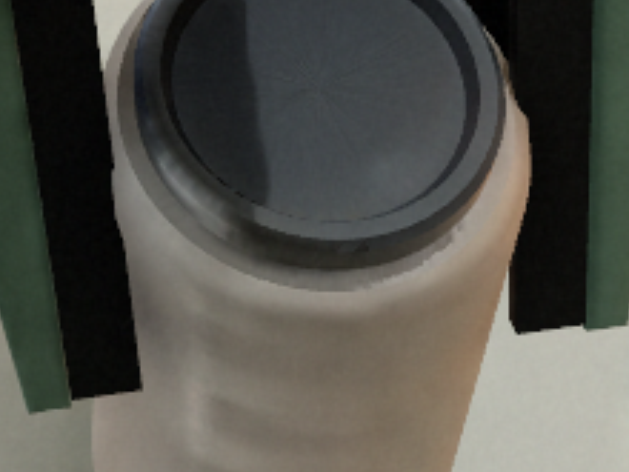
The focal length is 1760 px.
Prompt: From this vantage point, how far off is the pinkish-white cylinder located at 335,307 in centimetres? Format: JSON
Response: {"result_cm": 16.4}

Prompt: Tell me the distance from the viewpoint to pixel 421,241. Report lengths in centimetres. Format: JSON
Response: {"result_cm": 16.3}

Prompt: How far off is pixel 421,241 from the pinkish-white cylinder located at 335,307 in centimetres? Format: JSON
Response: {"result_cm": 1.0}

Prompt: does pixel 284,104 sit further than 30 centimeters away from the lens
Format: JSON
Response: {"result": false}

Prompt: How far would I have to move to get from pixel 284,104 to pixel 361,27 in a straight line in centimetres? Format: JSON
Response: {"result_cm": 1.1}

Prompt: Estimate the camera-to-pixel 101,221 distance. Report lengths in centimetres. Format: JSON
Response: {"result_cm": 17.2}

